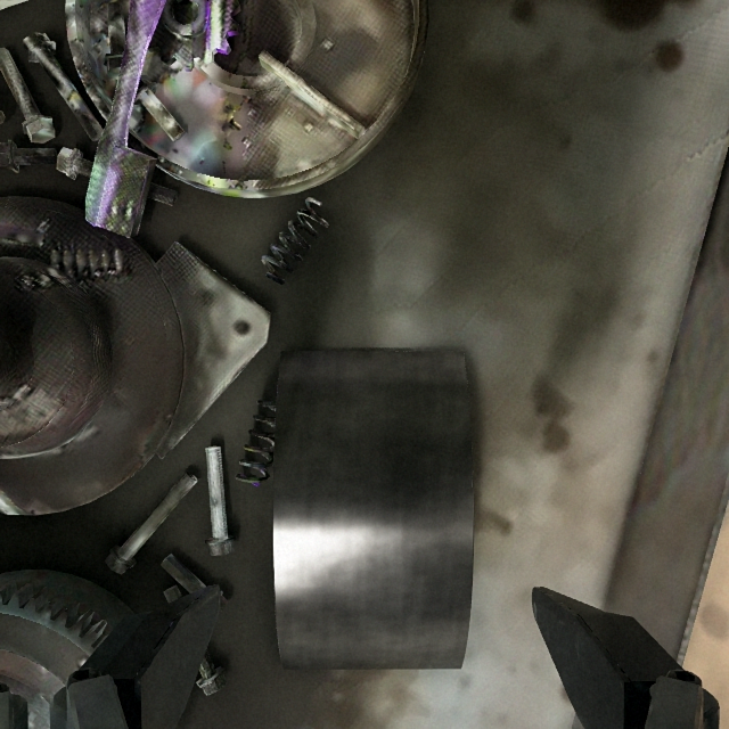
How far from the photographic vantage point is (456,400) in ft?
0.69

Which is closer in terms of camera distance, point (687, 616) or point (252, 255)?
point (687, 616)

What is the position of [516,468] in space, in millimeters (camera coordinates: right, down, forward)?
(54, 37, 225)

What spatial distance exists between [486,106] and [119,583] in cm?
21.1

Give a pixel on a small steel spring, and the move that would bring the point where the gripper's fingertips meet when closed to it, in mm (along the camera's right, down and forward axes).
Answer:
(308, 228), offset (-22, -107, 35)

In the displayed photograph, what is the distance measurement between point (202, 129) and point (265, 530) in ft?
0.46

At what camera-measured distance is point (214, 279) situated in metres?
0.22

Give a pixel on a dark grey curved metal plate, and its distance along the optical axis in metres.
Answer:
(374, 502), 0.200 metres

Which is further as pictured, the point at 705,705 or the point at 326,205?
the point at 326,205

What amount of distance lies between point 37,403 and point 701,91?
24.1cm

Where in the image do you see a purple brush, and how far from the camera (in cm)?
(113,197), 20.3 cm

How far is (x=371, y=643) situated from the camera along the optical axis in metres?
0.21

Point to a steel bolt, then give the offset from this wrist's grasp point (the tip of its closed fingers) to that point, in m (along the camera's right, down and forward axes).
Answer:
[125, 562], offset (-0.084, 0.006, 0.042)

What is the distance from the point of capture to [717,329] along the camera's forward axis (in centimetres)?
20.0

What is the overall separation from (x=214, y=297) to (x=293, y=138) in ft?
0.20

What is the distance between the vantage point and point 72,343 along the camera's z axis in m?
0.19

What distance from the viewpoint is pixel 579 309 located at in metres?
0.22

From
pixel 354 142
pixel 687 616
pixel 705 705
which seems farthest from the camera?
pixel 354 142

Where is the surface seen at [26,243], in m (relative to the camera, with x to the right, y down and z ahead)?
(-0.110, -0.040, 0.208)

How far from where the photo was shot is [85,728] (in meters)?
0.08

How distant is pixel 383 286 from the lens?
0.22 m
